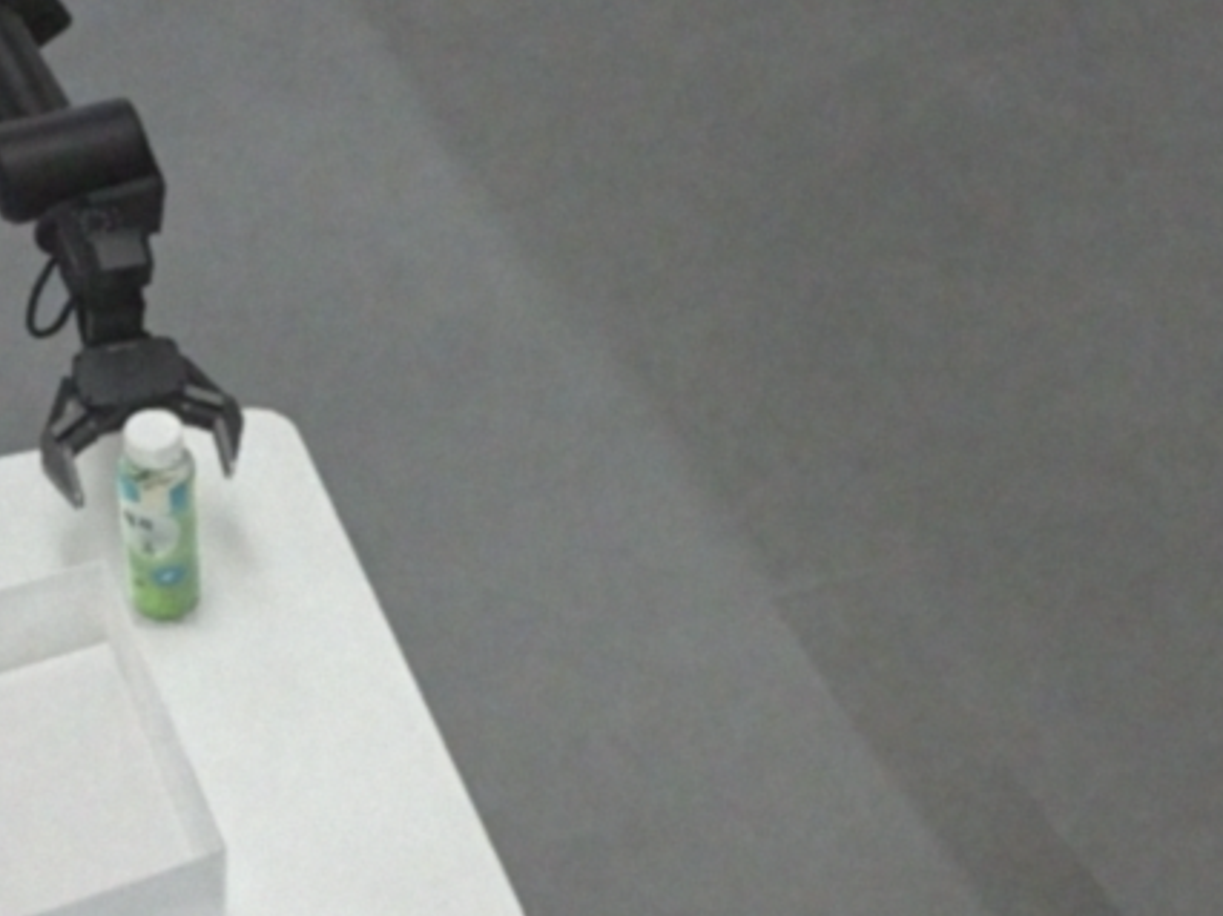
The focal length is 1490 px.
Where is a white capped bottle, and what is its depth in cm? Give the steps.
Location: (179, 590)
Edge pixels: (123, 534), (200, 528)
Span in the image = sqrt((200 - 123)**2 + (534 - 528)**2) = 77 px
True span ~ 5.6 cm
Distance from the camera = focal length * true span / span in the image = 1490 * 5.6 / 77 = 108.4 cm
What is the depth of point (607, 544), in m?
2.338
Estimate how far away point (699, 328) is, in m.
2.737
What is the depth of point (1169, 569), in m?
2.392
